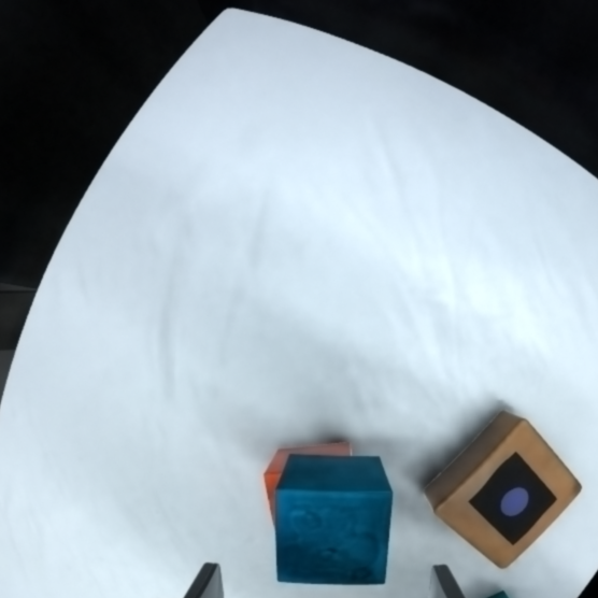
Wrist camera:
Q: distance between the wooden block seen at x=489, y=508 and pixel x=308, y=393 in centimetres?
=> 15.3
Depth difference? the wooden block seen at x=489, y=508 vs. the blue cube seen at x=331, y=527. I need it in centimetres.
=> 5.8
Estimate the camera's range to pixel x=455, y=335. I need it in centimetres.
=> 26.1
